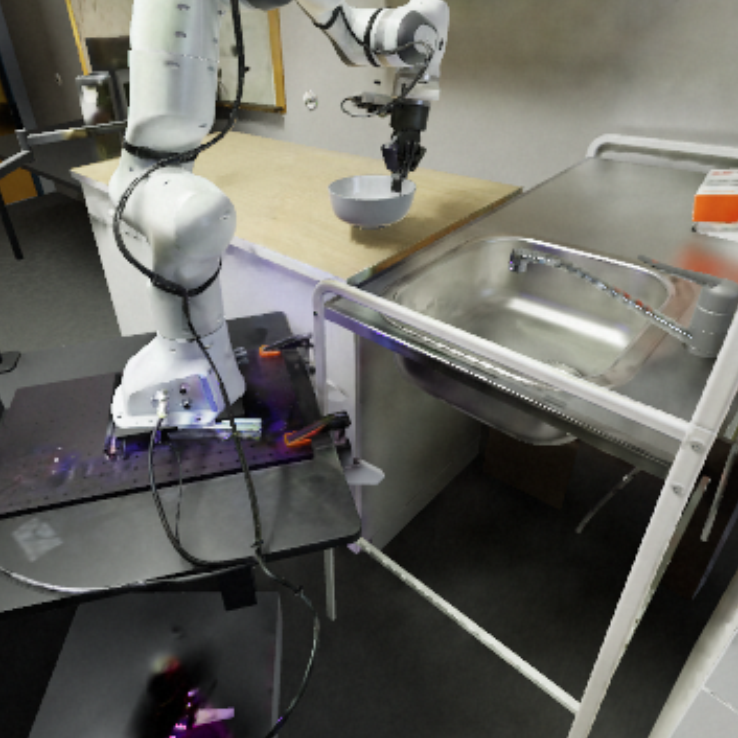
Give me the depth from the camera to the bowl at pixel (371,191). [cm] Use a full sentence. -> The bowl at pixel (371,191) lies at roughly 115.2 centimetres from the camera.
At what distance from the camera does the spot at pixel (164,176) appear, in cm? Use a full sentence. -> The range from the camera to the spot at pixel (164,176) is 65.0 centimetres.
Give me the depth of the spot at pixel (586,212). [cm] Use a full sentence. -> In this image, the depth of the spot at pixel (586,212) is roughly 124.3 centimetres.
